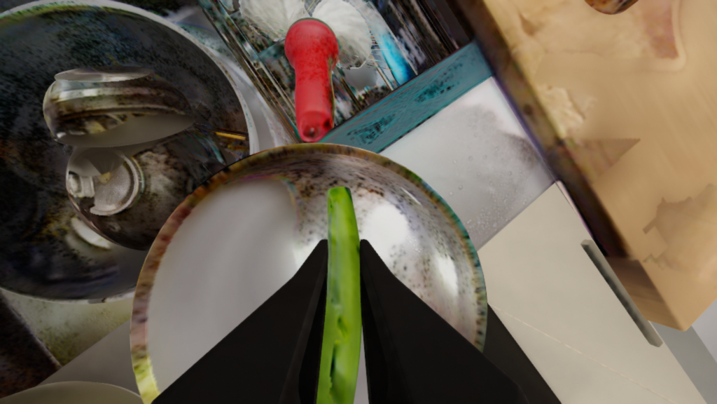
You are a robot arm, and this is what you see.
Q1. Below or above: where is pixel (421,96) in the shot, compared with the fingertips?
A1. Above

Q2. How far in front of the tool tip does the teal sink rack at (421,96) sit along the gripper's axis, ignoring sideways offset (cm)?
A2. About 12.3 centimetres

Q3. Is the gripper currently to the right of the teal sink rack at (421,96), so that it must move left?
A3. No

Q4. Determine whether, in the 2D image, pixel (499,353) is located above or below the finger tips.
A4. Below

